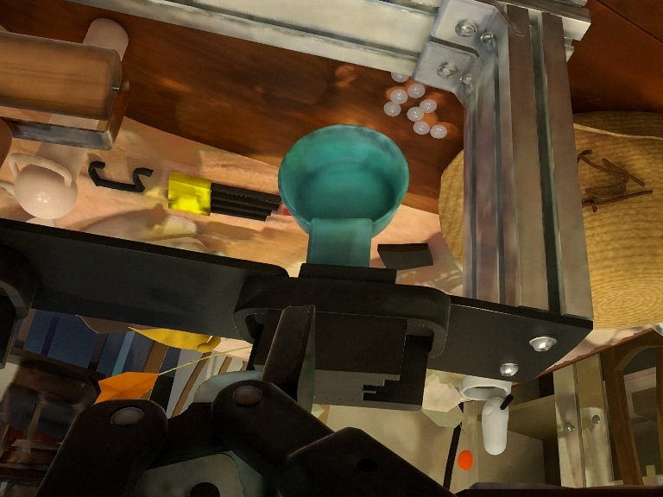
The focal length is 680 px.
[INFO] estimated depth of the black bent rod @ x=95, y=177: 0.712 metres.
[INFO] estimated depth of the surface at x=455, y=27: 0.442 metres.
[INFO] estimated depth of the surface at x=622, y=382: 1.422 metres.
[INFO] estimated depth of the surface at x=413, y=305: 0.293 metres.
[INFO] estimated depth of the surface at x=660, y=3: 0.464 metres.
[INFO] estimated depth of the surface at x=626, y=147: 0.544 metres.
